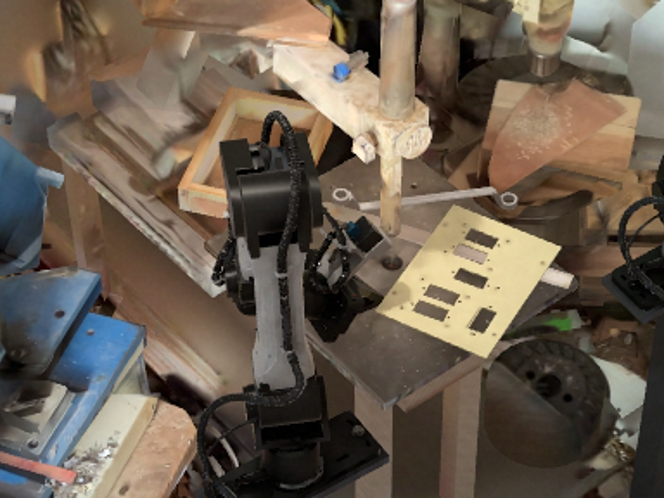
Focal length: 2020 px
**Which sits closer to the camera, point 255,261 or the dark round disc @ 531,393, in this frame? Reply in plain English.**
Point 255,261 sits closer.

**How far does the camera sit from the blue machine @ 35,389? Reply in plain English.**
2.20 meters from the camera.

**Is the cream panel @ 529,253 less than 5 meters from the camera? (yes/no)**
Yes.

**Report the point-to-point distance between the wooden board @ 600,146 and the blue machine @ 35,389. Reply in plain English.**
I'd say 0.97 meters.

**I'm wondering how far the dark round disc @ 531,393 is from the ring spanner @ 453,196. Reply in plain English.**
Around 0.43 meters, point to point.

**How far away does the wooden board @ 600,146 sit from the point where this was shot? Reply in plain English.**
Roughly 2.81 meters from the viewpoint.

